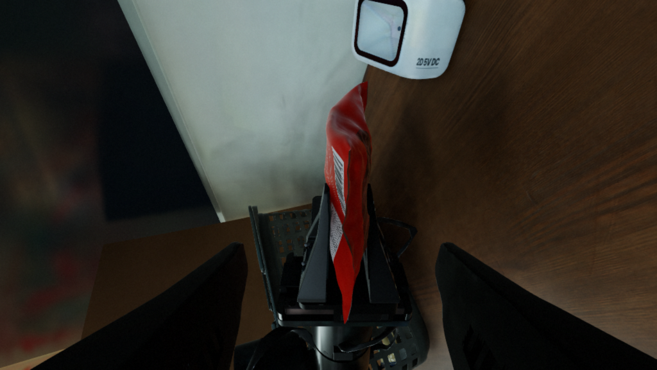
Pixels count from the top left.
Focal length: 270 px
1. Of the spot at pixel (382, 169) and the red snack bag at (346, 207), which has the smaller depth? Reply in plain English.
That would be the red snack bag at (346, 207).
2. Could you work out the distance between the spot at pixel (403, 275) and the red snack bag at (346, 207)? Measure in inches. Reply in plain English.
About 5.1in.
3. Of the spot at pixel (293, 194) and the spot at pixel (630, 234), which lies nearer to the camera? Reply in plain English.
the spot at pixel (630, 234)
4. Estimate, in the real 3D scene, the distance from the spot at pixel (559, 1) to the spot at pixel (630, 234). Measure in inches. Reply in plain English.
Close to 7.7in.
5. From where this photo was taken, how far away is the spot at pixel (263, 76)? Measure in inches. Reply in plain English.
About 19.6in from the camera.
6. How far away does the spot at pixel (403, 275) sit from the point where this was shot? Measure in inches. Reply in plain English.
The camera is 8.7in from the spot at pixel (403, 275).
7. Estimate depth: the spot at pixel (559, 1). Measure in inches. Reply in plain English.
That's 9.0in.
